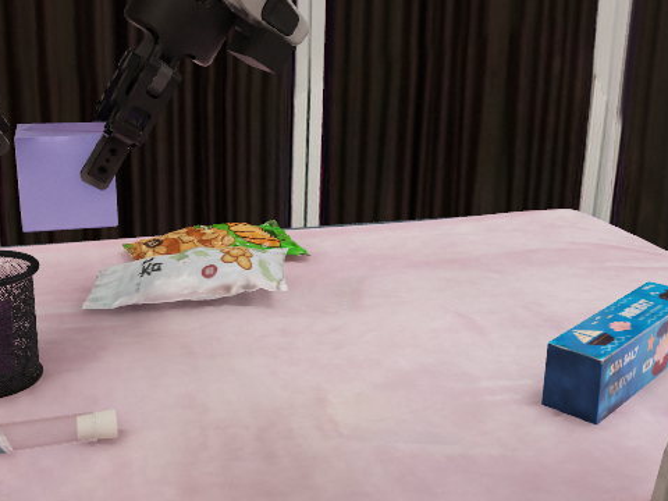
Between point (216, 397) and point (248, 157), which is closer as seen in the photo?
point (216, 397)

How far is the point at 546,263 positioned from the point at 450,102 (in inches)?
18.11

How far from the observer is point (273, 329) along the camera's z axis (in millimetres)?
820

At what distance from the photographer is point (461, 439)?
0.624 meters

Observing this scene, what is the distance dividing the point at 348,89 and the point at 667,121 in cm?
56.4

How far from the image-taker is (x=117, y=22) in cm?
129.7

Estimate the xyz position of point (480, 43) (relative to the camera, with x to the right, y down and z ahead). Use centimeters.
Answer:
(23.6, -33.3, 138.4)

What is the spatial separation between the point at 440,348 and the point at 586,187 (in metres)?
0.757

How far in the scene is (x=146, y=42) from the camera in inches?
26.70

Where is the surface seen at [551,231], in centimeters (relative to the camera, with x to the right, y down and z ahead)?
(29.9, -2.6, 117.7)

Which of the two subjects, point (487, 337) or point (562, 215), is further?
point (562, 215)

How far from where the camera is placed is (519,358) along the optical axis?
0.765 metres

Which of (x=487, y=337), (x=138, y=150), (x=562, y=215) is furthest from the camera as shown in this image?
(x=138, y=150)

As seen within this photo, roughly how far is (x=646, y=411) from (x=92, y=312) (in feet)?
1.699

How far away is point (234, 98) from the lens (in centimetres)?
141.5

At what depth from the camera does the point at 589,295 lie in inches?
36.62

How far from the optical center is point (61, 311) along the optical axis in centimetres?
85.4
